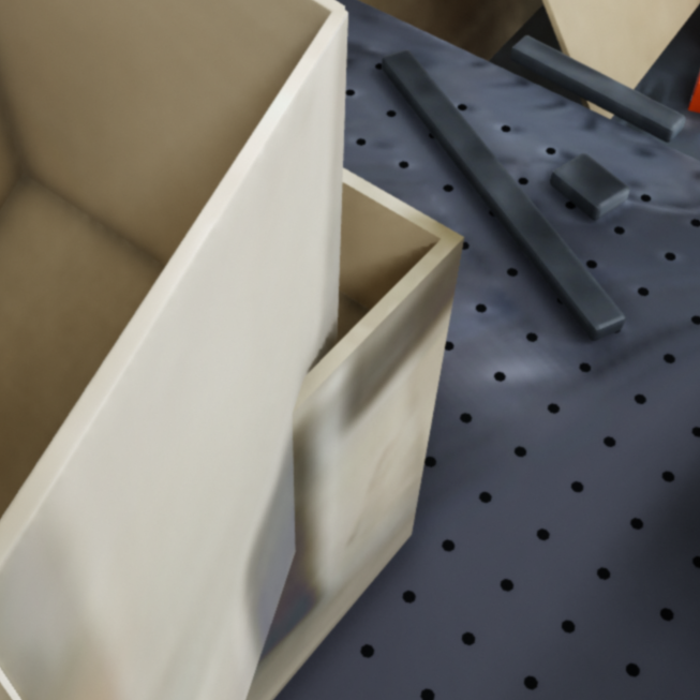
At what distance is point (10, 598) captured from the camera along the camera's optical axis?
4.05 inches

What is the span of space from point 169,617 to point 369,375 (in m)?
0.10

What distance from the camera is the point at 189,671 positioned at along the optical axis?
185 millimetres

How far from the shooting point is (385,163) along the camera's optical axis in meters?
0.51

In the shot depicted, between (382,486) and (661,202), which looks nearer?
(382,486)

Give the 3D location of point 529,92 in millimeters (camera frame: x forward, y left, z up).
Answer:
(540, -89, 128)

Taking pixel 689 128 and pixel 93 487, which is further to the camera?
pixel 689 128

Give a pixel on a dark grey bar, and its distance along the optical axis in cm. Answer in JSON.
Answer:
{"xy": [546, 238], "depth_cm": 47.1}

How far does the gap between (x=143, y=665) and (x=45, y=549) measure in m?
0.05

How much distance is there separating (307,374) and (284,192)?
0.07 metres

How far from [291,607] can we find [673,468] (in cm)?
17.8

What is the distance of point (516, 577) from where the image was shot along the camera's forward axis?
1.277ft

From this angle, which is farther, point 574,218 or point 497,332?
point 574,218

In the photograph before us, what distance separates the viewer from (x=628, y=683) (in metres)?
0.37

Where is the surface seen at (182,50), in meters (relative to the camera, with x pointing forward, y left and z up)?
(0.231, 0.036, 0.065)

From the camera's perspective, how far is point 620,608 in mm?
384

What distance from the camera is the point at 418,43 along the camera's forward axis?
22.05 inches

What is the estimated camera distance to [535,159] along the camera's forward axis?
0.51 m
